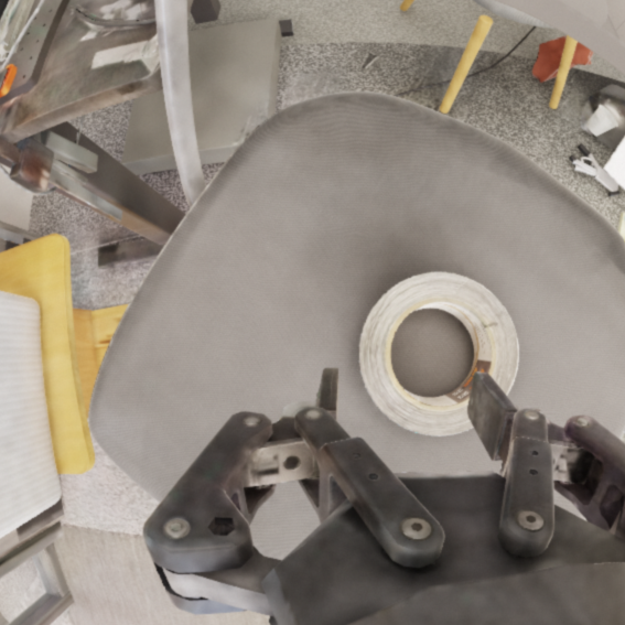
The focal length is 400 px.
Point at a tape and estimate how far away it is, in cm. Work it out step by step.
Location: (424, 413)
Edges: (380, 410), (494, 296)
Apparent size = sqrt((494 - 380)**2 + (410 - 296)**2) = 161 px
True size ~ 12.0 cm
Depth = focal length * true size / apparent size = 400 * 12.0 / 161 = 29.8 cm
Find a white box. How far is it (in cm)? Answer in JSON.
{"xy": [20, 402], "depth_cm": 34.0}
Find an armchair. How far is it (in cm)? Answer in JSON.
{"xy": [486, 22], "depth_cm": 71.2}
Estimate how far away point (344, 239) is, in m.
0.328
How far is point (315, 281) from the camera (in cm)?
32.8
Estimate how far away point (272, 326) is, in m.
0.327
